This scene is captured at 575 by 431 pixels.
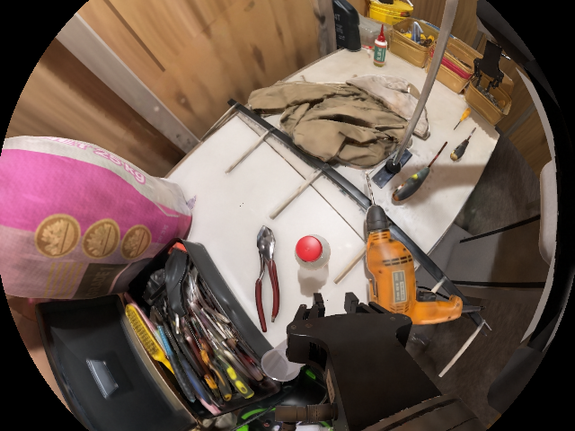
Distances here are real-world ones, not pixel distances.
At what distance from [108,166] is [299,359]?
1.089 ft

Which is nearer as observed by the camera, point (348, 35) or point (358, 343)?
point (358, 343)

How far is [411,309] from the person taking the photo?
0.900ft

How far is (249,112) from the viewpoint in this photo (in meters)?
0.493

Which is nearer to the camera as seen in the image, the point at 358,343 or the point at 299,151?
the point at 358,343

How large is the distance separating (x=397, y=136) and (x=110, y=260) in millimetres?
612

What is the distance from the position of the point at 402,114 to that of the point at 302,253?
406mm

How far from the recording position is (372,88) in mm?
380

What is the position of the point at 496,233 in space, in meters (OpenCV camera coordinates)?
(0.729, 0.064, 0.432)

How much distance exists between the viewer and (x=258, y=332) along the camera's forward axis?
1.155ft

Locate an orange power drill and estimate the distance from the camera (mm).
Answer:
(399, 292), 278 mm

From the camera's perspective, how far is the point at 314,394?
308 mm

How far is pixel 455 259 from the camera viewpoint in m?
0.654

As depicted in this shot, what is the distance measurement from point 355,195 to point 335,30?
612mm

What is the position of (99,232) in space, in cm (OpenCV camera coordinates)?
(-27.8, 2.5, 20.6)

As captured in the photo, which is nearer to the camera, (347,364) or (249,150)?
(347,364)

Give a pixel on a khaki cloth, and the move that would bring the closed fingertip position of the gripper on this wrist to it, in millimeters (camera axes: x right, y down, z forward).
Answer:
(330, 110), offset (49, -310, 212)

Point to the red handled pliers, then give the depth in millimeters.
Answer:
(266,237), 402 millimeters

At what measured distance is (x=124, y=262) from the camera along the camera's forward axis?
0.275 meters

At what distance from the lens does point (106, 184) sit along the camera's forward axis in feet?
0.676
